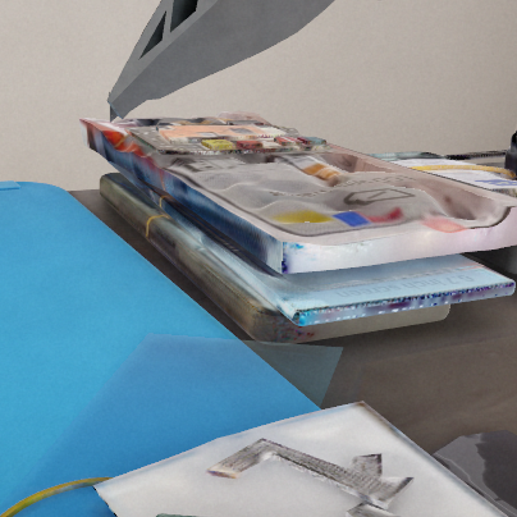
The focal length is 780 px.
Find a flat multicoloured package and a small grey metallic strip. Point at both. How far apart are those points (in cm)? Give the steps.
Flat multicoloured package: pixel (366, 209), depth ≈ 23.9 cm
Small grey metallic strip: pixel (367, 469), depth ≈ 15.0 cm
Gap in the image plane ≈ 6.9 cm
Depth gap = 23.9 − 15.0 = 8.9 cm
Total distance = √(gap in the image plane² + depth gap²) = √(6.9² + 8.9²) = 11.3 cm
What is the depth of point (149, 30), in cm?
15.2
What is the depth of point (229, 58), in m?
0.16
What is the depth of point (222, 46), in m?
0.16
